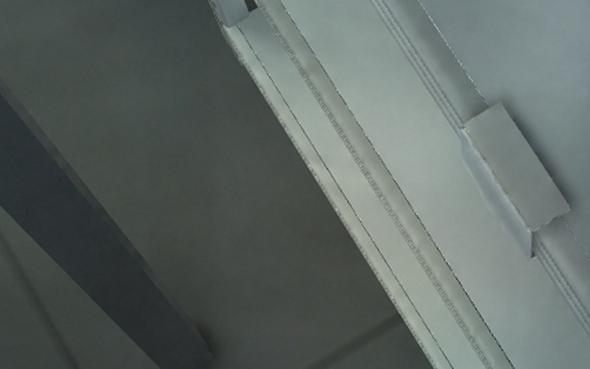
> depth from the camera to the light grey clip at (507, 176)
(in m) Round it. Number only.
0.9
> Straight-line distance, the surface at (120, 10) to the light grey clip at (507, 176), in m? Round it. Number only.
1.5
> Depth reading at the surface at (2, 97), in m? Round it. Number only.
1.3
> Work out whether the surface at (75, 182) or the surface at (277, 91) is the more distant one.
surface at (277, 91)
